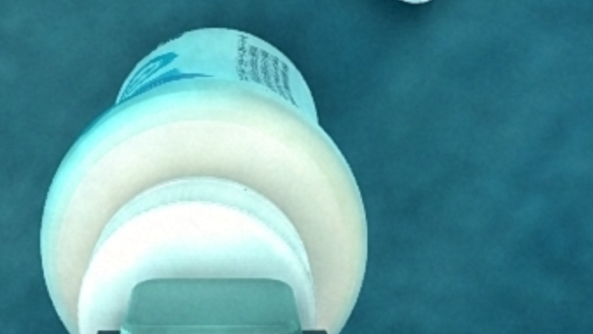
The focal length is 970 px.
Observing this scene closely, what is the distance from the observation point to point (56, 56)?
0.315 meters

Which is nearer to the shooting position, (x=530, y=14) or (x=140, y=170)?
(x=140, y=170)

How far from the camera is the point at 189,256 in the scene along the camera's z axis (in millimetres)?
157

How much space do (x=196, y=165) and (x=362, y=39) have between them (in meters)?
0.153

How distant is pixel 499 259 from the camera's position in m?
0.340

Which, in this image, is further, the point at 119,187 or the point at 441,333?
the point at 441,333

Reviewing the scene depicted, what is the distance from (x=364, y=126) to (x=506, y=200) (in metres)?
0.055

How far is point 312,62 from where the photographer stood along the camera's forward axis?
32.1 cm

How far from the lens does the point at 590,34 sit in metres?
0.324

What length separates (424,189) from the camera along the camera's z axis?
33.3 centimetres

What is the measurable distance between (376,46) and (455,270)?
0.082 m

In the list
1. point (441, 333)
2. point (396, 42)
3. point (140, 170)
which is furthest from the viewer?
point (441, 333)

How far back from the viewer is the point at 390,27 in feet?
1.048

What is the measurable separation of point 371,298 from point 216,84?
0.551ft

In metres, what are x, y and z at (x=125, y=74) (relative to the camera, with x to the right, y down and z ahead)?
(-0.056, -0.031, 0.318)

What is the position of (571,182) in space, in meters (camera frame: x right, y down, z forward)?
(0.092, 0.005, 0.336)

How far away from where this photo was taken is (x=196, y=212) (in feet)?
0.510

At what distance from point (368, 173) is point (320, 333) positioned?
0.594ft

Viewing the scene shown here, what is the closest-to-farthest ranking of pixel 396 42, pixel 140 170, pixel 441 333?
pixel 140 170 → pixel 396 42 → pixel 441 333

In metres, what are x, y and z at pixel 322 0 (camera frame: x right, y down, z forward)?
(0.008, -0.054, 0.316)

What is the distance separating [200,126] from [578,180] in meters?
0.192

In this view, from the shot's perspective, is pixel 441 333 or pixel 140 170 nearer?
pixel 140 170

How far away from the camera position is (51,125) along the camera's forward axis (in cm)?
32.0
